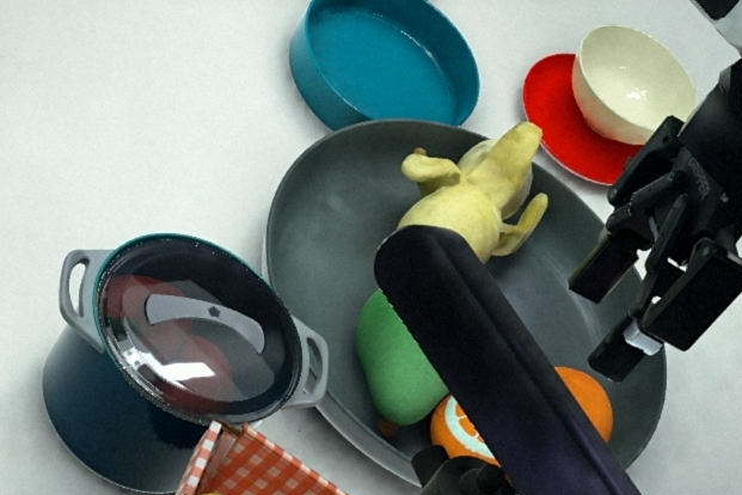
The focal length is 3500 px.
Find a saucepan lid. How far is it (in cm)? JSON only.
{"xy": [165, 343], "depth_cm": 173.6}
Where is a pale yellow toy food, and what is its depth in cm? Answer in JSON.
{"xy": [470, 194], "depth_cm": 193.4}
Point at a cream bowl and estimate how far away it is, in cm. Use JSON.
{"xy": [608, 87], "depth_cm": 210.8}
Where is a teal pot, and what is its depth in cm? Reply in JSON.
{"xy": [75, 371], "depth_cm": 175.7}
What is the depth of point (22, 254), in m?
1.845
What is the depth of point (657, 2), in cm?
219.1
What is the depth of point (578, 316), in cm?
200.3
